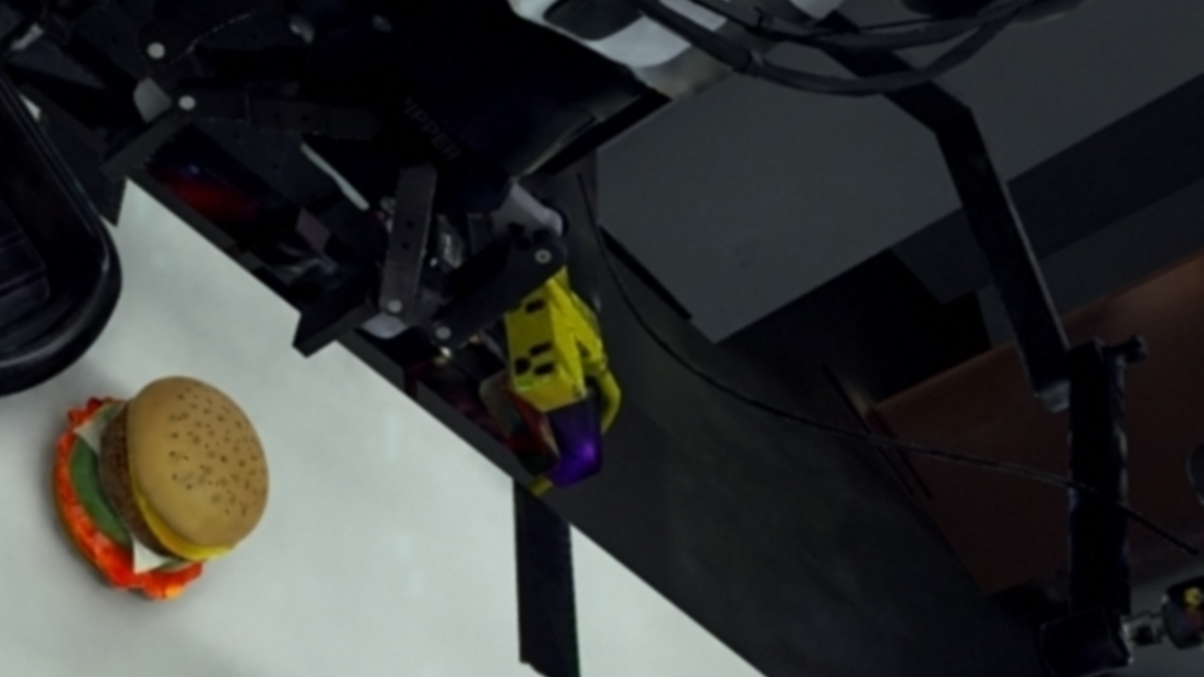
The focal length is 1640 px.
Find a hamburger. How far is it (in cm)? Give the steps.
Pixel: (189, 496)
Edge pixels: (72, 544), (238, 406)
Size in pixels = sqrt((238 - 72)^2 + (544 - 406)^2) = 216 px
True size: about 8.0 cm
Distance from the camera = focal length * true size / size in pixels = 1640 * 8.0 / 216 = 60.7 cm
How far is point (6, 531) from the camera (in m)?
0.590
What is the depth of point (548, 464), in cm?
87.7
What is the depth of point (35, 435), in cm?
62.2
